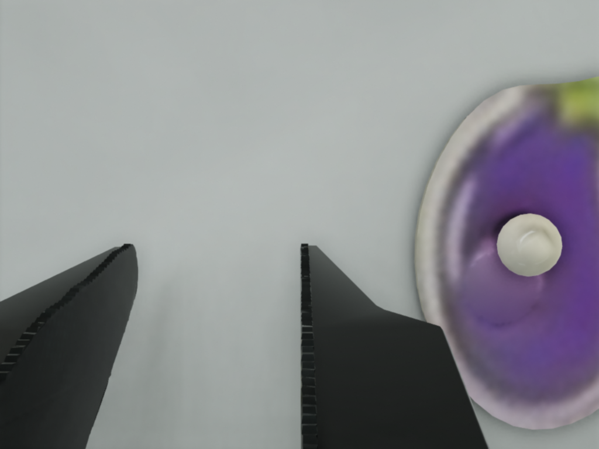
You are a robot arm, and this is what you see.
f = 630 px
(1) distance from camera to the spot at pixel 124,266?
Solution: Approx. 86 mm.
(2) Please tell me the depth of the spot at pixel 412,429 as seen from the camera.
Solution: Approx. 46 mm.
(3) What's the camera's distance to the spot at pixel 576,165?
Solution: Approx. 124 mm.
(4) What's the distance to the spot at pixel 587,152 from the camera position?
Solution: Approx. 124 mm.
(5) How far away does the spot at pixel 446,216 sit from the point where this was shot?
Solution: Approx. 125 mm.
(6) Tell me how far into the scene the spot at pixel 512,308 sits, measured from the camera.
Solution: Approx. 126 mm.
